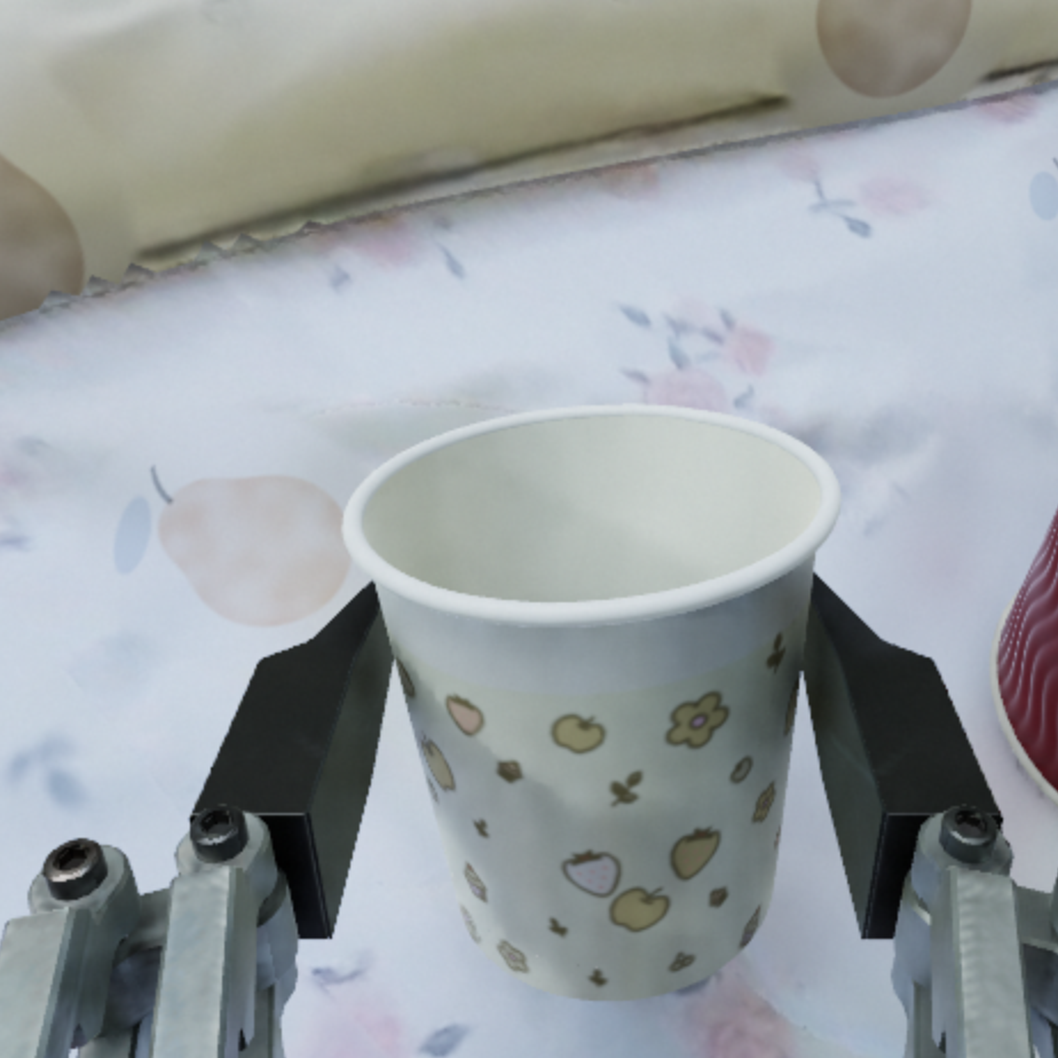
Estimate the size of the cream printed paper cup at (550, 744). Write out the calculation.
Physical size ≈ 9.0 cm
Opposite edges: (510, 975), (610, 405)
Apparent size = √((610 - 510)² + (975 - 405)²) = 579 px
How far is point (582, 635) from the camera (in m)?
0.121
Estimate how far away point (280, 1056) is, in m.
0.108
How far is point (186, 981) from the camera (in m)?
0.084
